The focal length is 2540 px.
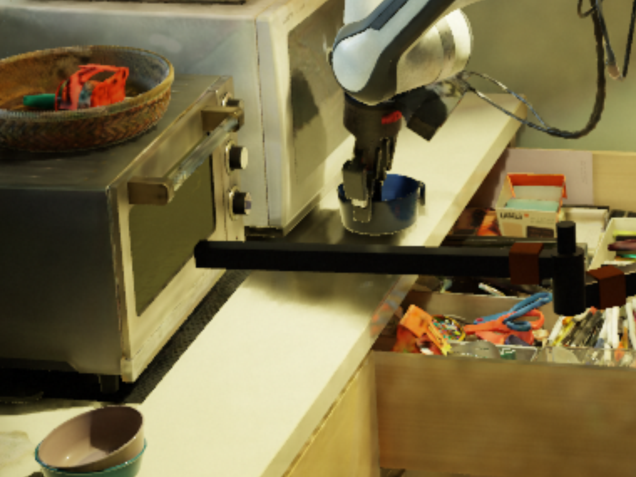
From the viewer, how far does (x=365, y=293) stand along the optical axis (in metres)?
3.098

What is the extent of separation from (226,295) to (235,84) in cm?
28.0

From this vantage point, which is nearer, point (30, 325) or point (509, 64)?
point (30, 325)

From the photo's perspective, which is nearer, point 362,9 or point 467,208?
point 362,9

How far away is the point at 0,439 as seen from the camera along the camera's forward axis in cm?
275.1

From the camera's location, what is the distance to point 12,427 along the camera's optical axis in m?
2.802

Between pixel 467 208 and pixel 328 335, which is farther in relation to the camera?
pixel 467 208

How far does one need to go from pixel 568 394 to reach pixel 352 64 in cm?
47.2

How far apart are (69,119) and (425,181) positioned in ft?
2.476

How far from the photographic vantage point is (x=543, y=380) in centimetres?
304.1

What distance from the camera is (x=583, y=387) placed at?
3.028 meters

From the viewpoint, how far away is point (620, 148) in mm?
3772

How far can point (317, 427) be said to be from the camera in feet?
9.382

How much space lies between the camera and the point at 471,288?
3612 millimetres

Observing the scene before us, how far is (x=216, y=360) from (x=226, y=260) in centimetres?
78.8

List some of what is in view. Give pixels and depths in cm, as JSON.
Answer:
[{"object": "wicker basket", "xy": [0, 86], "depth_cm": 303.1}, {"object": "pinkish-beige bowl", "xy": [116, 437], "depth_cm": 269.0}]

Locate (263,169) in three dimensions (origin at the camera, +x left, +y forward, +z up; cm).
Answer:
(6.9, 324.0, 8.7)

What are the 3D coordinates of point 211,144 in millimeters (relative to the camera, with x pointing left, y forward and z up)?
(122, 2920, 108)
